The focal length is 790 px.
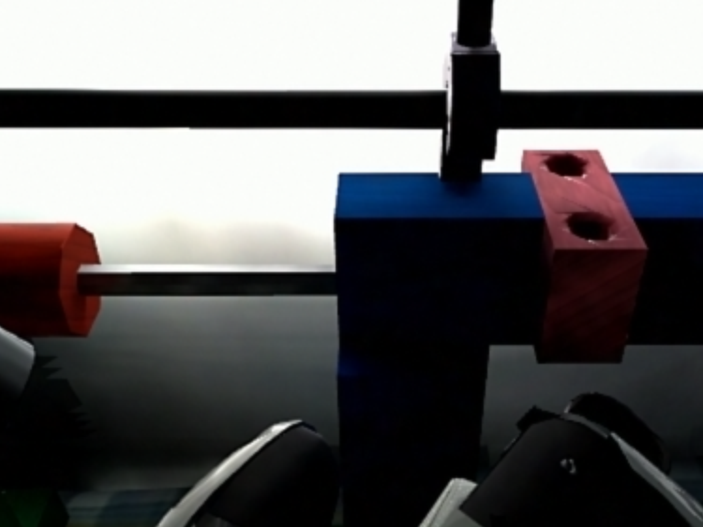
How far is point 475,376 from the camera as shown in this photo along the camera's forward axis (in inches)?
6.37

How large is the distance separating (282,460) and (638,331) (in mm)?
80

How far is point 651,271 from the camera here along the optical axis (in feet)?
0.48

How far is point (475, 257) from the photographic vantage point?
0.476 feet

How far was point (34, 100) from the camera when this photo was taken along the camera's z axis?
138 mm

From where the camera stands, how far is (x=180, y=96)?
13.7cm

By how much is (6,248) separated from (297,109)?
0.06 metres

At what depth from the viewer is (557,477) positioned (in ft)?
0.33

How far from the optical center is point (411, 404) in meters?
0.15

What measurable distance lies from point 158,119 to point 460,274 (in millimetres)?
61

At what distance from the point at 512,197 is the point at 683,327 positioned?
0.04 metres

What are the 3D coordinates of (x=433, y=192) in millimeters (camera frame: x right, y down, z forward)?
(16, -13, 149)

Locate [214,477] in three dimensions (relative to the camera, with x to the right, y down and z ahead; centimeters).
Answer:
(-2.9, 4.6, 16.8)

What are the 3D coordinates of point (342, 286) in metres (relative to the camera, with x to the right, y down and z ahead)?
(-0.002, 0.004, 0.150)

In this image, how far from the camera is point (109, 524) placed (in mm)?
404

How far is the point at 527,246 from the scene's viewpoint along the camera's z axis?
0.14m

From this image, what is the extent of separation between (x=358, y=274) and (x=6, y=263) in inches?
2.62

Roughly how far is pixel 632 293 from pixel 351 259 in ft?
0.17

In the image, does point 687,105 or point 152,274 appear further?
point 152,274
